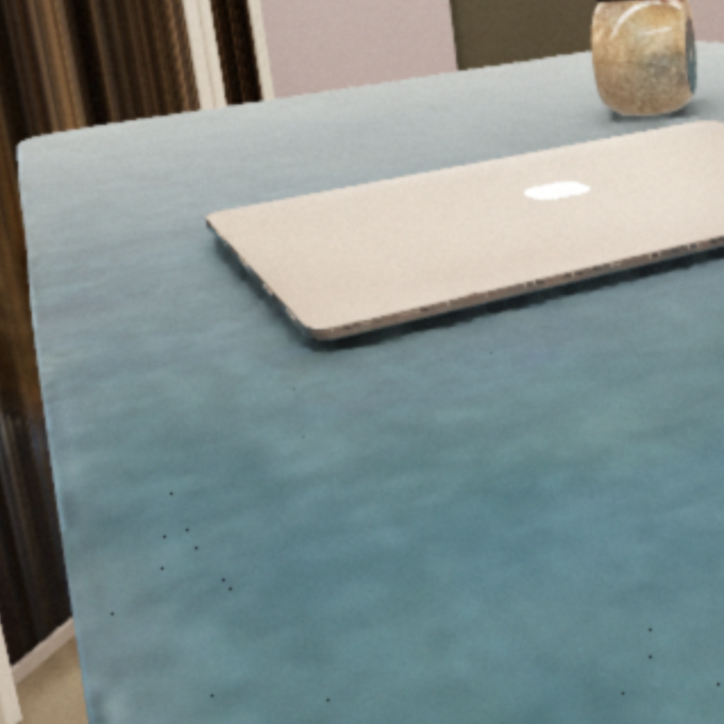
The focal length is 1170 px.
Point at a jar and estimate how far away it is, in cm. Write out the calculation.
Position in the image: (627, 80)
Edges: (638, 0), (650, 115)
Apparent size = √((650 - 638)² + (115 - 0)²) = 116 px
Real size ≈ 8.0 cm
Depth = focal length × real size / apparent size = 1170 × 8.0 / 116 = 80.7 cm
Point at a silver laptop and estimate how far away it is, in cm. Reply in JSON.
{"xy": [691, 173], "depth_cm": 55.9}
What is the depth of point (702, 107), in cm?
83.1
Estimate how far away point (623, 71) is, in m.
0.79
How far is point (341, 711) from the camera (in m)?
0.21
